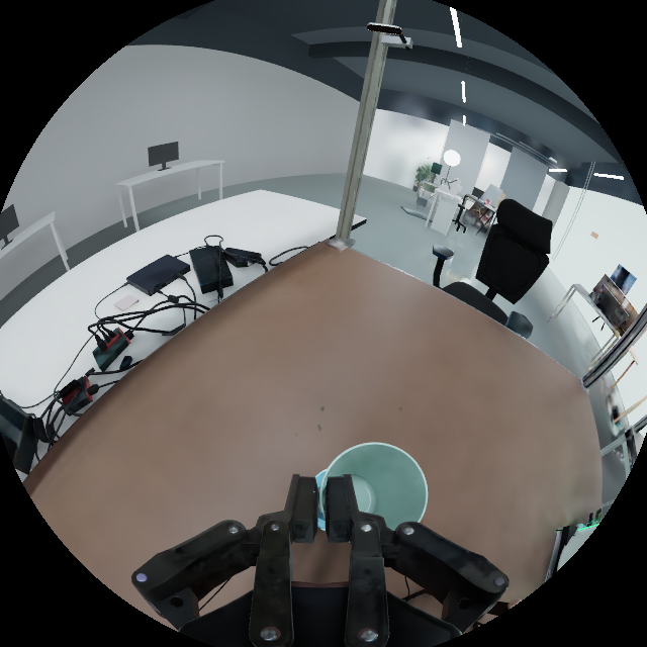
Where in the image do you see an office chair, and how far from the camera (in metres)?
[523, 228], 0.965 metres

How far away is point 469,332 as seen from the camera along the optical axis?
1.838ft

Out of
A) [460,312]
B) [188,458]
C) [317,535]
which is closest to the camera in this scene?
[317,535]

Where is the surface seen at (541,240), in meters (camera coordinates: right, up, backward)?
(1.275, 0.488, -0.892)

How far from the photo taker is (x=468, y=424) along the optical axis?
0.36 meters

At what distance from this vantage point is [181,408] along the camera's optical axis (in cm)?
31.8

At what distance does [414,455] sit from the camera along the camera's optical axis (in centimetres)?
31.7

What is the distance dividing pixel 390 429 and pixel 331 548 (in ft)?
0.69

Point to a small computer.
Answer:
[153,279]

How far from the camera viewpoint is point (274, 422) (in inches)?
13.22

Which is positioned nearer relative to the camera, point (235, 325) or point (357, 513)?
point (357, 513)

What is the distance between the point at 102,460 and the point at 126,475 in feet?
0.20

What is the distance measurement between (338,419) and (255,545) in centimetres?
30.0

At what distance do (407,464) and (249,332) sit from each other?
38.8cm

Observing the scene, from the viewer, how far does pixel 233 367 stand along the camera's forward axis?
39.4cm

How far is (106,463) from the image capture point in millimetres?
211

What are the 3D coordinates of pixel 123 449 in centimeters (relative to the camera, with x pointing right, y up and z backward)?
(-31.9, -20.1, -24.0)

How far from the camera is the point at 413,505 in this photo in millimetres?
126

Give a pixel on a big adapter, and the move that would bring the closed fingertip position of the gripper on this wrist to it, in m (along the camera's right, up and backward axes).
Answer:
(209, 268), offset (-0.300, 0.256, -0.430)

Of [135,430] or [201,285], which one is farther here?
[201,285]
